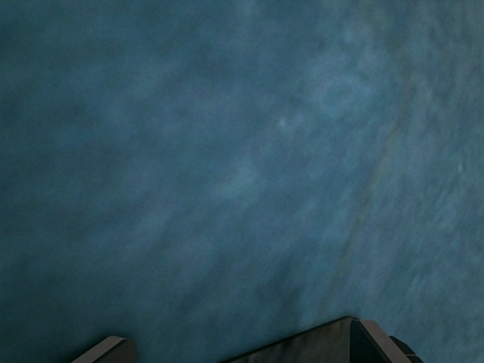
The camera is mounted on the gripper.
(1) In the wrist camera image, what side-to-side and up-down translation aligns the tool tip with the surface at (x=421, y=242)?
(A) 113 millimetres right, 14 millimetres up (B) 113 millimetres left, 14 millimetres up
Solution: A
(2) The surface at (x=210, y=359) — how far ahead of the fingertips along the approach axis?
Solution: 7 millimetres
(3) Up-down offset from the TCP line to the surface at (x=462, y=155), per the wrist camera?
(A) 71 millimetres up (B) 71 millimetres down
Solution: A
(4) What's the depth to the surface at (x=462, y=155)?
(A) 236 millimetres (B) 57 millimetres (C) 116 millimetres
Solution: A
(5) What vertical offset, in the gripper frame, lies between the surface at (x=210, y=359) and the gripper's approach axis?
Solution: 10 millimetres down
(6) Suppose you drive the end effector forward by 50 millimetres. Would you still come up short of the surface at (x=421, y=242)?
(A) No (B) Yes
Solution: B
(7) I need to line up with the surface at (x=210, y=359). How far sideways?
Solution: 12 millimetres left
